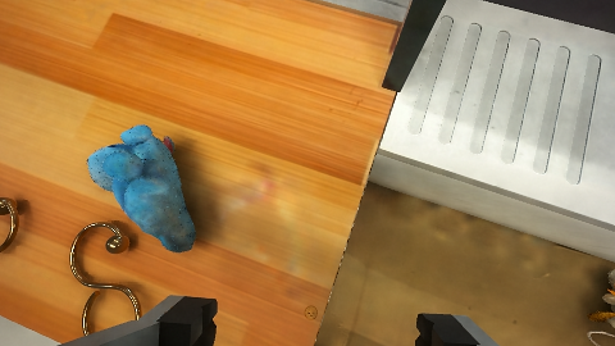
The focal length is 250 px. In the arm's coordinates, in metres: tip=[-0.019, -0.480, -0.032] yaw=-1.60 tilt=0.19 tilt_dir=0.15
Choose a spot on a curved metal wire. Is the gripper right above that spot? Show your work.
Curved metal wire: at (3, 205)
Going straight down, the gripper lands at: (319, 285)
Offset right in the picture ≈ -0.184 m
Offset up in the picture ≈ 0.031 m
Picture right, in the arm's axes = (cos(yaw), sin(yaw)) = (cos(-1.60), sin(-1.60)) = (-0.029, -1.000)
Picture up, in the arm's axes = (-sin(yaw), cos(yaw)) = (1.000, -0.029)
Move = offset right × picture right + offset up × picture up = -0.184 × (-0.029, -1.000) + 0.031 × (1.000, -0.029) = (0.036, 0.183) m
New position = tip + move = (-0.019, -0.480) + (0.036, 0.183) = (0.017, -0.297) m
Distance to move = √(0.036² + 0.183²) = 0.187 m
Lined up (within 0.02 m)? 0.187 ≥ 0.02, so no
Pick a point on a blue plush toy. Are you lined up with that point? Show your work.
Blue plush toy: at (145, 172)
Going straight down, the gripper lands at: (319, 285)
Offset right in the picture ≈ -0.086 m
Offset up in the picture ≈ 0.052 m
Picture right, in the arm's axes = (cos(yaw), sin(yaw)) = (cos(-1.60), sin(-1.60)) = (-0.029, -1.000)
Picture up, in the arm's axes = (-sin(yaw), cos(yaw)) = (1.000, -0.029)
Move = offset right × picture right + offset up × picture up = -0.086 × (-0.029, -1.000) + 0.052 × (1.000, -0.029) = (0.054, 0.084) m
New position = tip + move = (-0.019, -0.480) + (0.054, 0.084) = (0.035, -0.396) m
Distance to move = √(0.054² + 0.084²) = 0.100 m
Lined up (within 0.02 m)? 0.100 ≥ 0.02, so no
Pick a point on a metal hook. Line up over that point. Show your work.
Metal hook: at (115, 244)
Going straight down, the gripper lands at: (319, 285)
Offset right in the picture ≈ -0.111 m
Offset up in the picture ≈ 0.015 m
Picture right, in the arm's axes = (cos(yaw), sin(yaw)) = (cos(-1.60), sin(-1.60)) = (-0.029, -1.000)
Picture up, in the arm's axes = (-sin(yaw), cos(yaw)) = (1.000, -0.029)
Move = offset right × picture right + offset up × picture up = -0.111 × (-0.029, -1.000) + 0.015 × (1.000, -0.029) = (0.018, 0.111) m
New position = tip + move = (-0.019, -0.480) + (0.018, 0.111) = (-0.001, -0.369) m
Distance to move = √(0.018² + 0.111²) = 0.112 m
Lined up already (within 0.02 m)? 0.112 ≥ 0.02, so no
